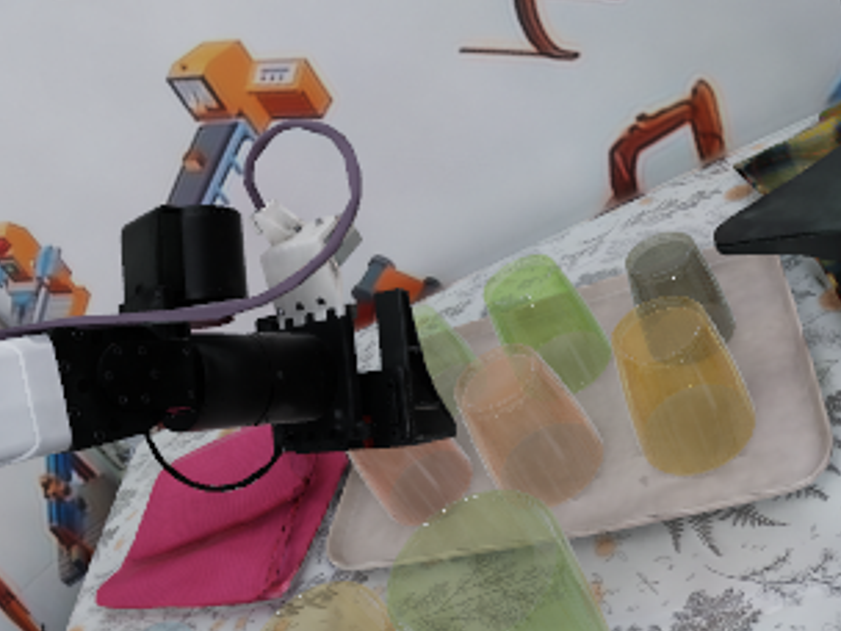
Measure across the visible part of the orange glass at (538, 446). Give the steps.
Actual size ≈ 11.4 cm
Endpoints: (479, 357), (572, 497)
Size in pixels = √((572 − 479)² + (497 − 357)²) = 168 px
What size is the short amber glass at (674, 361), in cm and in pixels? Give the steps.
Actual size ≈ 11.4 cm
Endpoints: (654, 299), (711, 469)
Size in pixels = √((711 − 654)² + (469 − 299)²) = 179 px
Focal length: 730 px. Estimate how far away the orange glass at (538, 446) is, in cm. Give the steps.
Distance from the camera = focal length × actual size / size in pixels = 730 × 11.4 / 168 = 49.5 cm
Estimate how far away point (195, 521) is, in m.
0.653
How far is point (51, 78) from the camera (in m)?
0.674
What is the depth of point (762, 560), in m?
0.374
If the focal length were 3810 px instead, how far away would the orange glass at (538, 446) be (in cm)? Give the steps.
Distance from the camera = focal length × actual size / size in pixels = 3810 × 11.4 / 168 = 258.5 cm
